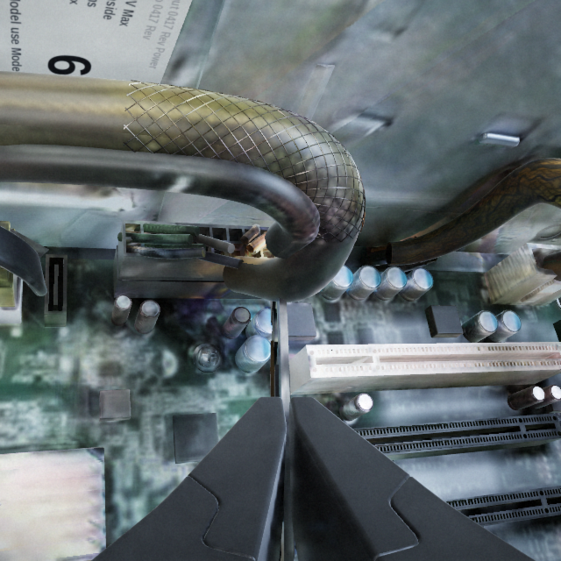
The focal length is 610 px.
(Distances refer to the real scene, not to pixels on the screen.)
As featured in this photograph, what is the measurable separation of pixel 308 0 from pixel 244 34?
13mm

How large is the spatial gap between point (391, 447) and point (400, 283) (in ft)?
0.17

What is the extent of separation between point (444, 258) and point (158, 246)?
107mm

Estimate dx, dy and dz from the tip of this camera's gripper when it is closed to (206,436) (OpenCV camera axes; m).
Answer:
(-0.019, 0.014, 0.045)

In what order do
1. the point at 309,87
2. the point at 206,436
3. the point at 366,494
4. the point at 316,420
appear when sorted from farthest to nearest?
the point at 206,436, the point at 309,87, the point at 316,420, the point at 366,494

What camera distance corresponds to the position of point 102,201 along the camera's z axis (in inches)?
6.30

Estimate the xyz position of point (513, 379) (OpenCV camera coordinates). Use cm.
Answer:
(7.1, 3.0, 18.8)

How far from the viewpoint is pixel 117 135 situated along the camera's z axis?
9.3 centimetres

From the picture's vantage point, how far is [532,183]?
157 millimetres

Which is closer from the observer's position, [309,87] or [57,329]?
[309,87]

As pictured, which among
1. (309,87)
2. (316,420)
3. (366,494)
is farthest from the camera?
(309,87)

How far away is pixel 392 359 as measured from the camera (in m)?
0.17

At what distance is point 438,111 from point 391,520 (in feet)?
0.34

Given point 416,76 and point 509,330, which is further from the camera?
point 509,330

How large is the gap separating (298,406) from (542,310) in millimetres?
144

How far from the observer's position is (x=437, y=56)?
125mm

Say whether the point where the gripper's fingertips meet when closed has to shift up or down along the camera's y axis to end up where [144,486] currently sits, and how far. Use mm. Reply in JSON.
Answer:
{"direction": "down", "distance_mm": 24}

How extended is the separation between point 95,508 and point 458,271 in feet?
0.45

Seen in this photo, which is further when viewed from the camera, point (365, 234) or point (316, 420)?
point (365, 234)

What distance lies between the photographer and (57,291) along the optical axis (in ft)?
0.50

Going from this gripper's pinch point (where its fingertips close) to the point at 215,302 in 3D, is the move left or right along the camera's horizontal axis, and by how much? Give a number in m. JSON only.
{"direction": "left", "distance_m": 0.019}

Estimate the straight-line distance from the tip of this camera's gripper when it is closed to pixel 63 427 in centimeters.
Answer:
6.5

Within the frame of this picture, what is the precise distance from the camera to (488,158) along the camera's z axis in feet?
0.53

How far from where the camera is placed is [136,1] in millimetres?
105

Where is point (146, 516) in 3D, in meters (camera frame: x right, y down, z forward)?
(-0.014, 0.025, 0.064)

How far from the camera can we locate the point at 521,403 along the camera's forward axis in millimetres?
187

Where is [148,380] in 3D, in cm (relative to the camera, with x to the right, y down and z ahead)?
(-3.4, 2.6, 15.9)
